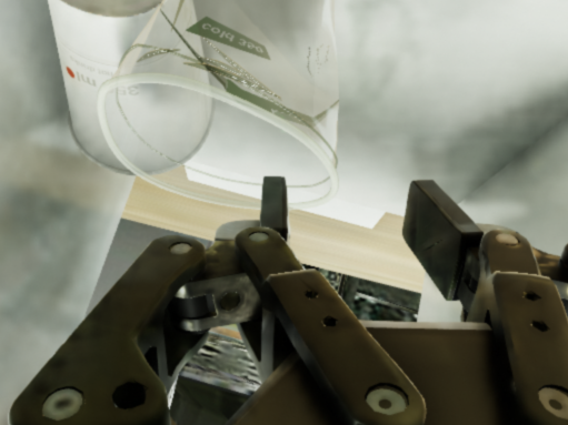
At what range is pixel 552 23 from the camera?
0.789ft

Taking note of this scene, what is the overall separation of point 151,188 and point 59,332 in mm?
305

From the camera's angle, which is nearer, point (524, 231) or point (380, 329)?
point (380, 329)

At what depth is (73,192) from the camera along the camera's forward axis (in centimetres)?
35.4

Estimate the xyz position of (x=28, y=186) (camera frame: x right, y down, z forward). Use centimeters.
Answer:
(-14.7, -1.5, 29.0)

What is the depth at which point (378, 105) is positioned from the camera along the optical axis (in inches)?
13.21

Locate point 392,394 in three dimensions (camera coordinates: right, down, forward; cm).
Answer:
(1.6, 2.7, 7.7)

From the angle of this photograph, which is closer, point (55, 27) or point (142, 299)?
point (142, 299)

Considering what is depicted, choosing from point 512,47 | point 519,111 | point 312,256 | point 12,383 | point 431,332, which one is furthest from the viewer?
point 312,256

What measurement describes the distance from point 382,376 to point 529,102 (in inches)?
10.40

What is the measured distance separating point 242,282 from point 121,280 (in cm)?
2.9

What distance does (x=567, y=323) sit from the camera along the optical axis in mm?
94

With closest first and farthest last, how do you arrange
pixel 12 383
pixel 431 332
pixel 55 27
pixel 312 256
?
pixel 431 332 < pixel 55 27 < pixel 12 383 < pixel 312 256

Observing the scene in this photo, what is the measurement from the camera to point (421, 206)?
15.9 centimetres

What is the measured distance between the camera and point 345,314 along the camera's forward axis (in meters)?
0.093

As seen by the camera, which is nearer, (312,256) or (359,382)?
(359,382)

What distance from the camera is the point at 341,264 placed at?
0.794 m

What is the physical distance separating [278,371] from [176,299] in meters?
0.036

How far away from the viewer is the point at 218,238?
0.132m

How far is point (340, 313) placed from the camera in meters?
0.093

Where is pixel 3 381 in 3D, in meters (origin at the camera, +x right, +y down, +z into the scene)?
(-0.180, 0.108, 0.321)

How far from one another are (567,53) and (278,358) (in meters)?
0.229

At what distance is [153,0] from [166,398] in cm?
19.5
